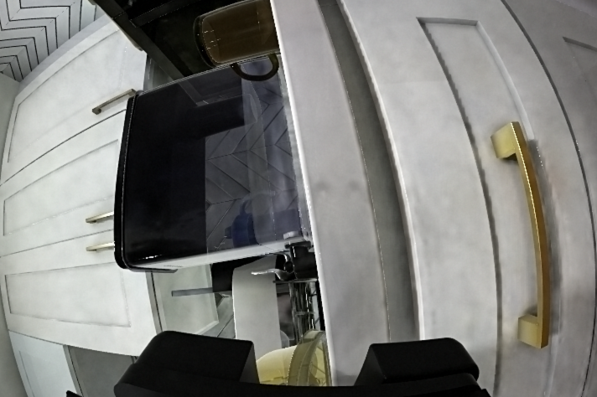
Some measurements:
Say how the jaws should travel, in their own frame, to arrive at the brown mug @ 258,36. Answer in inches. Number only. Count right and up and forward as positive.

(-1.7, 9.9, 6.5)

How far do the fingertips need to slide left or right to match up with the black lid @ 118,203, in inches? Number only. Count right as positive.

-9.4

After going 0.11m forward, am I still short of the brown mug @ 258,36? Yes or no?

yes

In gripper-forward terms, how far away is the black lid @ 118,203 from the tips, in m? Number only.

0.191

